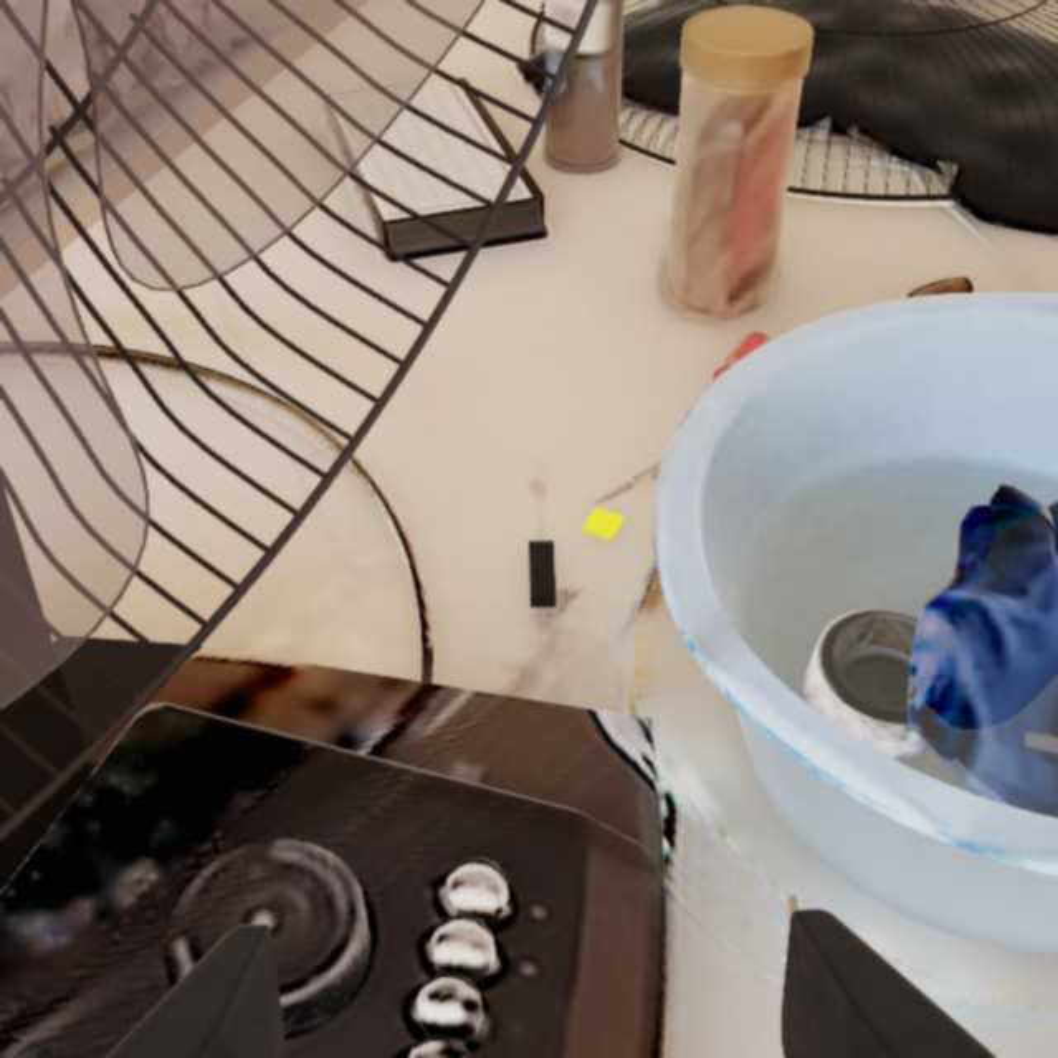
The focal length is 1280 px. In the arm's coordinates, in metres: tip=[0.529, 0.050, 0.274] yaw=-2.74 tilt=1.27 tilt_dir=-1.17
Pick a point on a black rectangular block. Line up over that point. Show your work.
Black rectangular block: at (548, 592)
Going straight down, the gripper lands: below the picture
Offset right in the picture ≈ 0.016 m
Offset up in the picture ≈ 0.333 m
Picture right, in the arm's axes = (cos(yaw), sin(yaw)) = (cos(-2.74), sin(-2.74)) = (-0.920, -0.391)
Picture up, in the arm's axes = (-sin(yaw), cos(yaw)) = (0.391, -0.920)
Move = offset right × picture right + offset up × picture up = 0.016 × (-0.920, -0.391) + 0.333 × (0.391, -0.920) = (0.115, -0.313) m
New position = tip + move = (0.529, 0.050) + (0.115, -0.313) = (0.644, -0.263) m
Distance to move = √(0.115² + (-0.313)²) = 0.333 m
Lined up already (within 0.02 m)? 0.333 ≥ 0.02, so no
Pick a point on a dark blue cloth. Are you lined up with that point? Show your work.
Dark blue cloth: at (1000, 564)
Going straight down, the gripper lands: below the picture
Offset right in the picture ≈ 0.176 m
Offset up in the picture ≈ 0.272 m
Picture right, in the arm's axes = (cos(yaw), sin(yaw)) = (cos(-2.74), sin(-2.74)) = (-0.920, -0.391)
Picture up, in the arm's axes = (-sin(yaw), cos(yaw)) = (0.391, -0.920)
Move = offset right × picture right + offset up × picture up = 0.176 × (-0.920, -0.391) + 0.272 × (0.391, -0.920) = (-0.056, -0.319) m
New position = tip + move = (0.529, 0.050) + (-0.056, -0.319) = (0.473, -0.269) m
Distance to move = √((-0.056)² + (-0.319)²) = 0.324 m
Lined up (within 0.02 m)? 0.324 ≥ 0.02, so no
